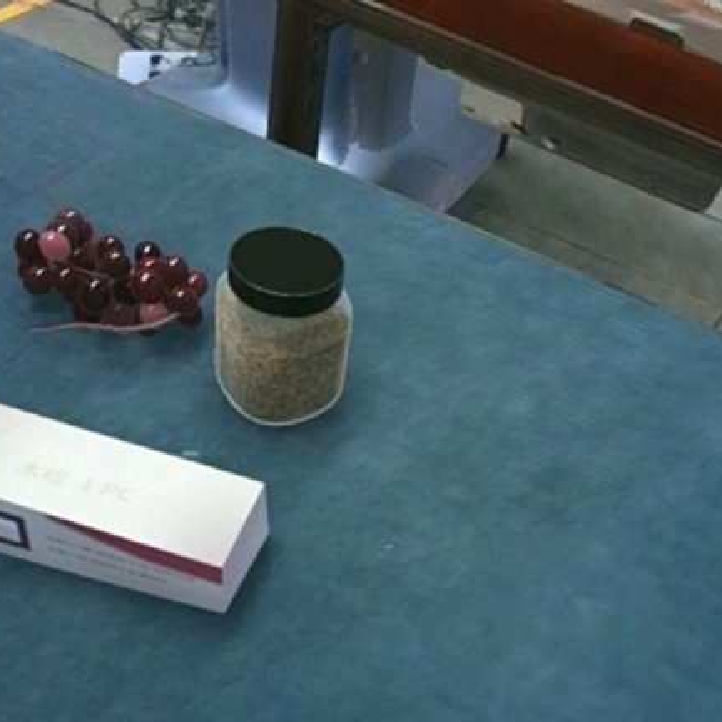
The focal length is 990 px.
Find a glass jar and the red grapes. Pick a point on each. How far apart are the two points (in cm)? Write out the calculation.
Glass jar: pixel (274, 356), depth ~ 55.5 cm
Red grapes: pixel (76, 233), depth ~ 63.1 cm
Offset across the image ~ 16.7 cm
Depth offset = 63.1 - 55.5 = 7.6 cm
Total distance = sqrt(offset across the image**2 + depth offset**2) = sqrt(16.7**2 + 7.6**2) = 18.3 cm
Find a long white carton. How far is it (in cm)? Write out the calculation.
Location: (172, 508)
Opposite edges: (38, 562), (78, 427)
Size in the image = sqrt((78 - 38)**2 + (562 - 427)**2) = 141 px
Real size ~ 7.2 cm
Distance from the camera = focal length * real size / size in the image = 990 * 7.2 / 141 = 50.6 cm
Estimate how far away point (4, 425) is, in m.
0.508
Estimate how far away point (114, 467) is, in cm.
50.4
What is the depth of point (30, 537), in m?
0.495
